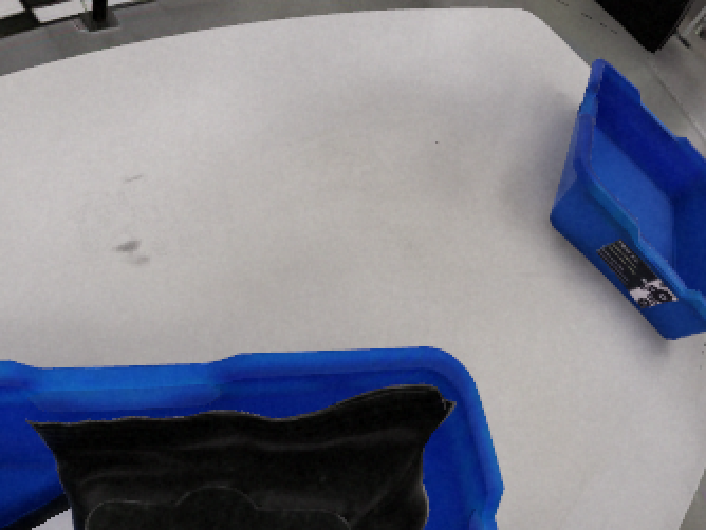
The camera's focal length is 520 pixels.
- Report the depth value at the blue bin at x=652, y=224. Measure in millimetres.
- 580 millimetres
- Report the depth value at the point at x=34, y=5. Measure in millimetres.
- 1385 millimetres
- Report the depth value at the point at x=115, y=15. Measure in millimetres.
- 1466 millimetres
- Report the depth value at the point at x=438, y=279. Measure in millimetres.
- 377 millimetres
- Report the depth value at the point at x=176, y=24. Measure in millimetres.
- 1578 millimetres
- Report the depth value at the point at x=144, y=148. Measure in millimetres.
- 329 millimetres
